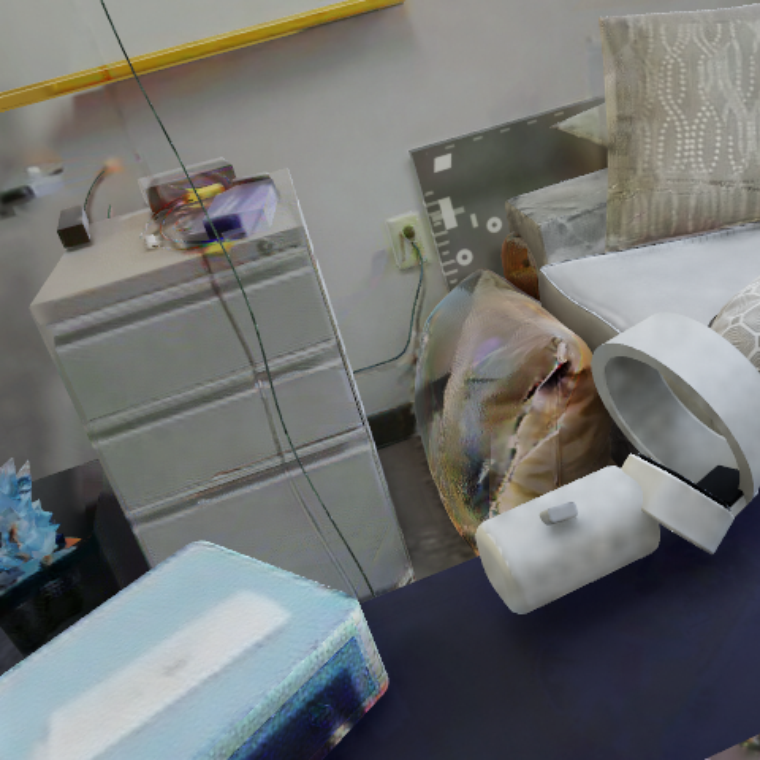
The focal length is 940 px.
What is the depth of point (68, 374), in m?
1.339
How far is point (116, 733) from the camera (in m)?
0.313
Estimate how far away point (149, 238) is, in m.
1.444
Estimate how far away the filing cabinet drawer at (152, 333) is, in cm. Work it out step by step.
True size ≈ 15.4 cm
Endpoints: (140, 294), (171, 393)
Size in pixels = √((171 − 140)² + (393 − 294)²) = 104 px
Distance from the camera = focal length × true size / size in pixels = 940 × 15.4 / 104 = 139.2 cm
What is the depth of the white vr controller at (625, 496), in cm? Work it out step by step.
True size ≈ 12.0 cm
Endpoints: (560, 596), (728, 342)
Size in pixels = √((728 − 560)² + (596 − 342)²) = 305 px
Distance from the camera = focal length × true size / size in pixels = 940 × 12.0 / 305 = 37.0 cm
